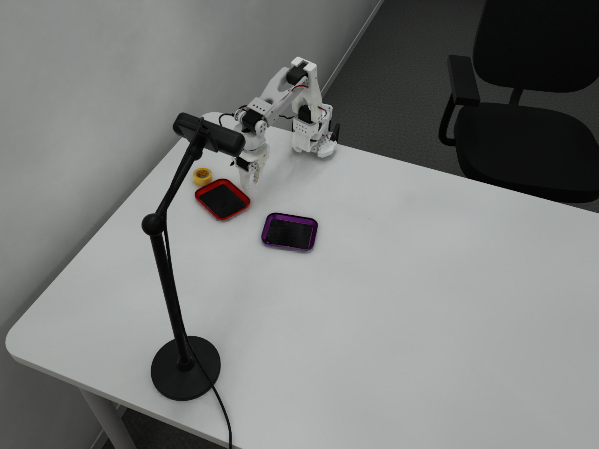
### the depth at the red dish @ 214,193, in cm? Leave out the unit.
107.9

### Which is the more faraway one, the point at 104,431 or the purple dish @ 275,235?
point at 104,431

### Which sits in front relative to the camera, the point at 502,192 or the point at 597,415?
point at 597,415

### Where along the depth axis is the point at 518,155, counting from the camera, in cm? Leave out the unit.
163.6

